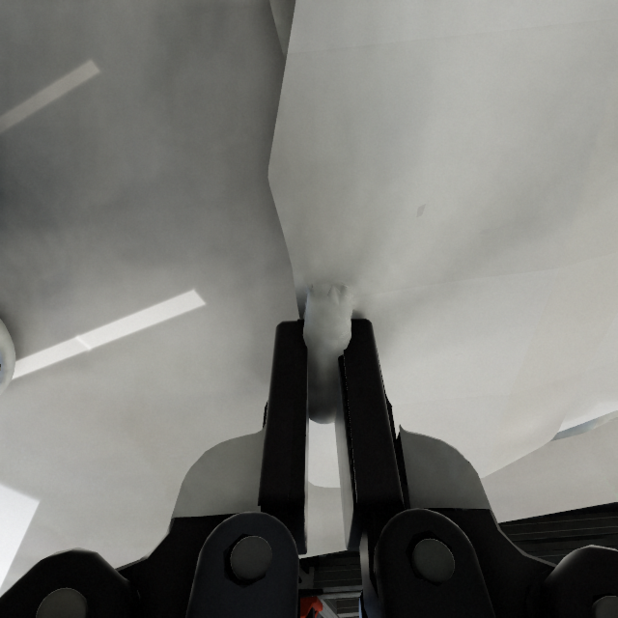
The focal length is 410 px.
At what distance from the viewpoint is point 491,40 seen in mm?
58

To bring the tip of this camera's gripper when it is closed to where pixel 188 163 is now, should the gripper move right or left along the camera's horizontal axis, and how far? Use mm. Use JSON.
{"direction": "left", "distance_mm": 30}

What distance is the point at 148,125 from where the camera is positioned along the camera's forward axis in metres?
0.09

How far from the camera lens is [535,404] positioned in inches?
4.37

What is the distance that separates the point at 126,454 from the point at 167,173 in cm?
13.4

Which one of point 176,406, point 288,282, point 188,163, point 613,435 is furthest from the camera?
point 613,435

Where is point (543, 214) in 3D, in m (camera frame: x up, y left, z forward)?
(0.017, -0.042, 0.072)

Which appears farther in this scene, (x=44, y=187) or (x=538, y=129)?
(x=44, y=187)

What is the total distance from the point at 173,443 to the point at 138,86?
0.450ft

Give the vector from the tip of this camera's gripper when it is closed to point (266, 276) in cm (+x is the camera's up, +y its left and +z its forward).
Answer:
(1.8, 1.5, 2.4)

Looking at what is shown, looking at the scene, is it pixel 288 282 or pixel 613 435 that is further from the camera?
pixel 613 435

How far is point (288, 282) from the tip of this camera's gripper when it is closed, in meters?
0.03

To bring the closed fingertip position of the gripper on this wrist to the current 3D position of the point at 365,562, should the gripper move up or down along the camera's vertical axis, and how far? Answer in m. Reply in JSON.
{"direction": "down", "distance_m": 0.026}

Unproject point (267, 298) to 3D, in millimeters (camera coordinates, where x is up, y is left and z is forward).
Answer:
(3, 12, 118)

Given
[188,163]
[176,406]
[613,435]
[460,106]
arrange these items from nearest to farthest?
[460,106] → [188,163] → [176,406] → [613,435]

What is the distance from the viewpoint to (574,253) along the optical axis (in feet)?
0.26

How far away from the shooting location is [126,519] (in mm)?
223

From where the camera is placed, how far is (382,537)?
0.159 feet

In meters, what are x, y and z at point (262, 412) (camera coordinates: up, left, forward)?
(-0.040, 0.018, 0.157)

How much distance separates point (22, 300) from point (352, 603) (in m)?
0.41

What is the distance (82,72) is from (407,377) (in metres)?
0.09

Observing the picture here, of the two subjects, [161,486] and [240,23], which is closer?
[240,23]

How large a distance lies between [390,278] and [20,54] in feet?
0.27

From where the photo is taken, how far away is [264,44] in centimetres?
7.6

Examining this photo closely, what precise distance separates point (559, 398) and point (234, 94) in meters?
0.11

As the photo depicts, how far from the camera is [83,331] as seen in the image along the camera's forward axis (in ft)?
0.41

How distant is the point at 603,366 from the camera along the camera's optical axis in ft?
0.36
